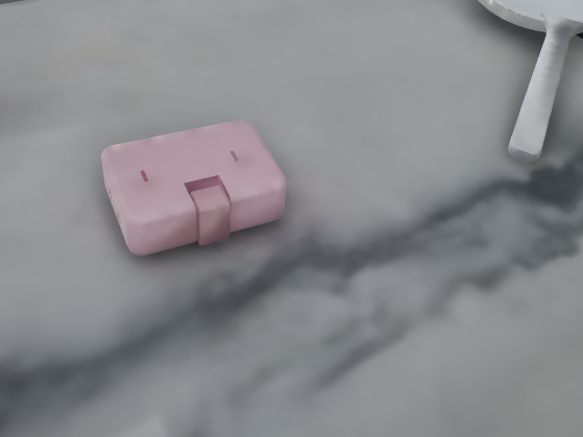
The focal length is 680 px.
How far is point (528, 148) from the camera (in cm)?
32.8
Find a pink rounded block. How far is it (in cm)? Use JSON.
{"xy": [204, 168], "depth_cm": 27.0}
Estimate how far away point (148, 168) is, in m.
0.27
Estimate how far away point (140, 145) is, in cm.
27.5
